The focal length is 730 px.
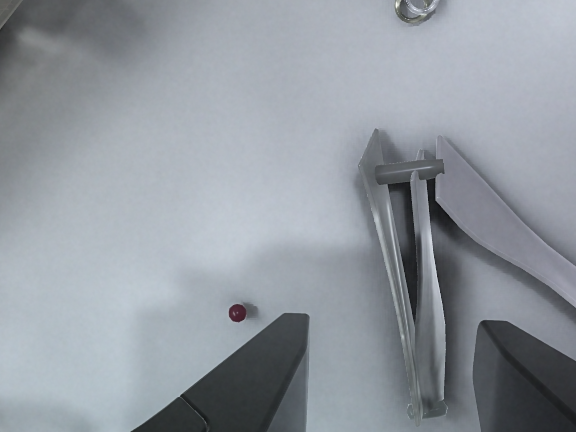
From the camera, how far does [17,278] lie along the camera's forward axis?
0.534 ft

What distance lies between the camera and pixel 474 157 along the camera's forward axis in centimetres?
14.4

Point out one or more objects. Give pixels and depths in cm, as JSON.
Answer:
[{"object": "nail clipper", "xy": [505, 236], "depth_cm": 14.1}, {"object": "ring", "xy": [422, 14], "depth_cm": 13.3}]

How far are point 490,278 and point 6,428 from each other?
118mm

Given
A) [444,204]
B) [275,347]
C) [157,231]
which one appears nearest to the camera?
[275,347]

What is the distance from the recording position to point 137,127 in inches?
5.86

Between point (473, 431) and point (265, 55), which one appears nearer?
point (265, 55)

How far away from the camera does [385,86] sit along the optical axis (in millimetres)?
141

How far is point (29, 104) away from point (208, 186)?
1.57 inches

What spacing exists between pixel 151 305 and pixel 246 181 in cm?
3.6

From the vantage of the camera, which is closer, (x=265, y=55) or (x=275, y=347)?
(x=275, y=347)

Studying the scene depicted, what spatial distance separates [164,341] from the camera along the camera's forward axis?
0.539 ft

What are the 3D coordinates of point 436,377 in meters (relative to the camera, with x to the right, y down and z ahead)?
(0.032, 0.034, 0.155)

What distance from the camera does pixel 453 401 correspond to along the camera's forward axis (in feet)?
0.530

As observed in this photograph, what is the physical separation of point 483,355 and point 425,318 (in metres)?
0.045

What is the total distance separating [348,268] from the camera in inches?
6.06

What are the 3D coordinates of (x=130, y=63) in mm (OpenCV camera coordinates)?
(-31, -30, 145)

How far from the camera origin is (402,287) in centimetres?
14.8
